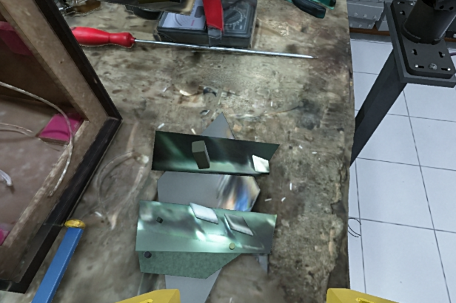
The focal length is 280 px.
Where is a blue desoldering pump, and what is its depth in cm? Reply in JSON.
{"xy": [53, 278], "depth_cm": 26.0}
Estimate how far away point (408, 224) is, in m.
1.159
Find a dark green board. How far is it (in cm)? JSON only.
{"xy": [252, 154], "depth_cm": 34.3}
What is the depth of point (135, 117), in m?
0.386
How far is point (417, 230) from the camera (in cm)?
114.6
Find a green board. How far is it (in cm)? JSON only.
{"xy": [205, 242], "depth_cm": 28.6}
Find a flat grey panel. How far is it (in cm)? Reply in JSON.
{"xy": [217, 189], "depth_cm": 32.0}
